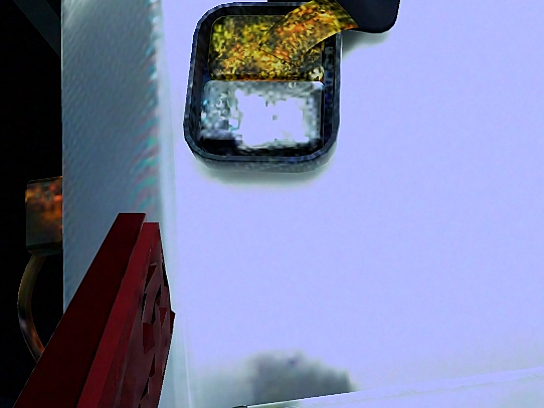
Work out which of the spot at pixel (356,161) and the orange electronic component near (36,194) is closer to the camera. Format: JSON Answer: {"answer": "spot at pixel (356,161)"}
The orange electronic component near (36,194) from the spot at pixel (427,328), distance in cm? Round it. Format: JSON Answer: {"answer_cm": 19}
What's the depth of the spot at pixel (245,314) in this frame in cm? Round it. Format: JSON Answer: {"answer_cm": 14}
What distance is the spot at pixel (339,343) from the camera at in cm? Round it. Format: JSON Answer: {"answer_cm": 14}
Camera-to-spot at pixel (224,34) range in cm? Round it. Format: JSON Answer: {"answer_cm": 15}
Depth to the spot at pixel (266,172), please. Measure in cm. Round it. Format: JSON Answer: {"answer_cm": 15}
